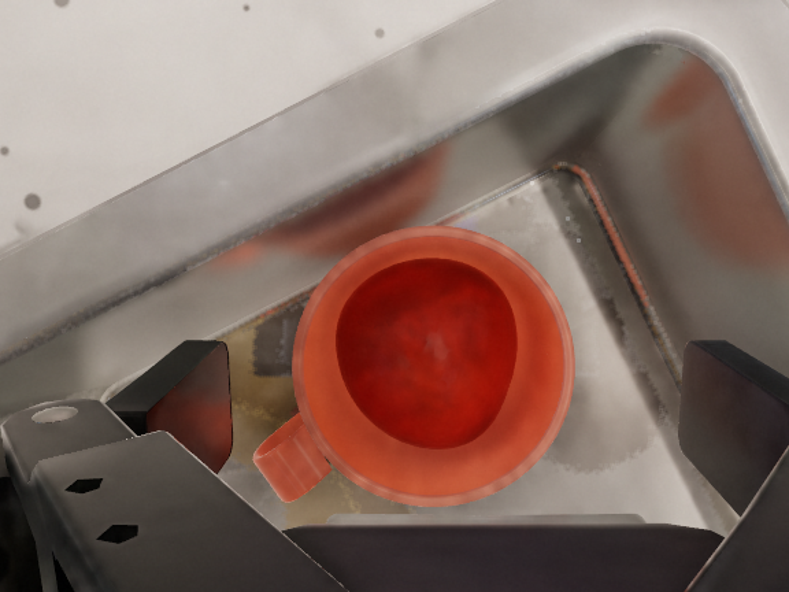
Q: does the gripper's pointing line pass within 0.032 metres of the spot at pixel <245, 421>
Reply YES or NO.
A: NO
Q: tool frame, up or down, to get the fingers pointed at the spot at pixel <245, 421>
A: Move down.
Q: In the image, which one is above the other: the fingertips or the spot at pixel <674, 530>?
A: The fingertips appear above the spot at pixel <674, 530> in the image.
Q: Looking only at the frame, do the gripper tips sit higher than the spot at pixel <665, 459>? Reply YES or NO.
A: YES.
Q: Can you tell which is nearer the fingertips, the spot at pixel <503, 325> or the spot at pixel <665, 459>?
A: That would be the spot at pixel <503, 325>.
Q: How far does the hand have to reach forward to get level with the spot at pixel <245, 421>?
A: Approximately 0.033 metres.
